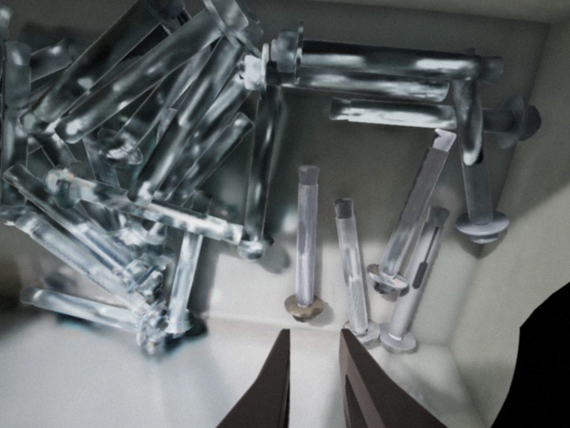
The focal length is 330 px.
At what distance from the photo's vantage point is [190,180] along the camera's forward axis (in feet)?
0.522

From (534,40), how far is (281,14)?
108mm

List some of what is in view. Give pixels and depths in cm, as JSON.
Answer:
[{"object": "grey metal fastener", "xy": [370, 271], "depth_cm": 17.0}, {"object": "sleeve anchor", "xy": [71, 180], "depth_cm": 14.3}, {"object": "grey metal cylinder", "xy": [307, 292], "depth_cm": 17.8}]

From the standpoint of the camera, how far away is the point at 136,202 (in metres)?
0.136

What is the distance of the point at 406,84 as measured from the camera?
13.3 centimetres

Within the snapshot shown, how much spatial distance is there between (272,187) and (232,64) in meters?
0.065

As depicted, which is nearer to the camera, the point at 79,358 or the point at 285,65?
the point at 285,65

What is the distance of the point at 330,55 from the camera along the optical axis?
119 millimetres

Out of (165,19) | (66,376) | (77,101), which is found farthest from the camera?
(66,376)

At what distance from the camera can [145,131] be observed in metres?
0.153

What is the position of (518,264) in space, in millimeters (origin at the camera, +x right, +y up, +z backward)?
(102, -22, -142)

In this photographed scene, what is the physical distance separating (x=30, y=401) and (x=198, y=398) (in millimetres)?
72

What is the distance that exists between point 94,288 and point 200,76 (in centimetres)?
15.3

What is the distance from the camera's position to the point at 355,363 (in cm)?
9.3

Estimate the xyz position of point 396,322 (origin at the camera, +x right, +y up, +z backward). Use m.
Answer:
(0.061, -0.059, -0.180)

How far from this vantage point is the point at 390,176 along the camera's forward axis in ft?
0.534

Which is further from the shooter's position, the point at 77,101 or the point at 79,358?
the point at 79,358

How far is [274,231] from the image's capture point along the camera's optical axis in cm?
18.0
